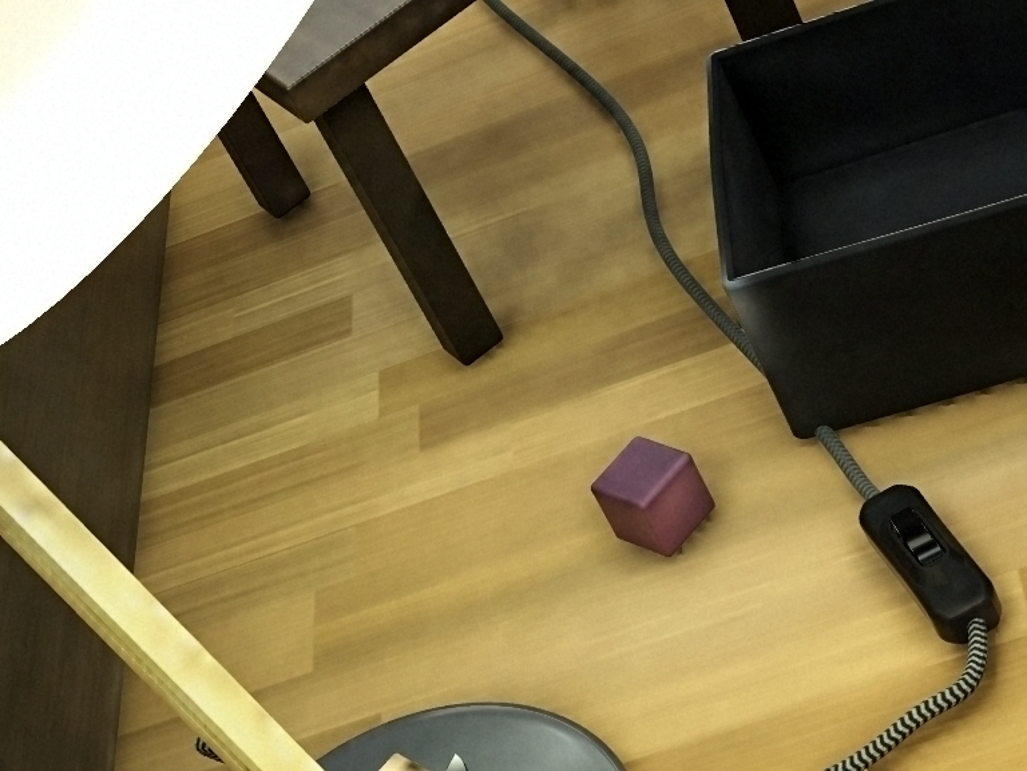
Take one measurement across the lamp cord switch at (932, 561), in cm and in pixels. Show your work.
True size ≈ 2.1 cm
Opposite edges: (902, 585), (959, 542)
Size in pixels = sqrt((959 - 902)^2 + (585 - 542)^2) = 71 px
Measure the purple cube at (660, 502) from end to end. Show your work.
True size ≈ 3.5 cm
Opposite edges: (612, 460), (693, 531)
Size in pixels = sqrt((693 - 612)^2 + (531 - 460)^2) = 108 px
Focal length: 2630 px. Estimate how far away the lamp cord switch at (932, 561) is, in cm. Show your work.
Distance = focal length * true size / size in pixels = 2630 * 2.1 / 71 = 77.8 cm
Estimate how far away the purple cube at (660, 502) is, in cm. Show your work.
Distance = focal length * true size / size in pixels = 2630 * 3.5 / 108 = 85.2 cm
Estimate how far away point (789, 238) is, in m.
0.928
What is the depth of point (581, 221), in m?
1.004
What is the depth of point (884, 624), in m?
0.789
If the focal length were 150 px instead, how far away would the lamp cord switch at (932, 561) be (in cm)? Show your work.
Distance = focal length * true size / size in pixels = 150 * 2.1 / 71 = 4.4 cm
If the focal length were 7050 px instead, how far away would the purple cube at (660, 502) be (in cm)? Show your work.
Distance = focal length * true size / size in pixels = 7050 * 3.5 / 108 = 228.5 cm
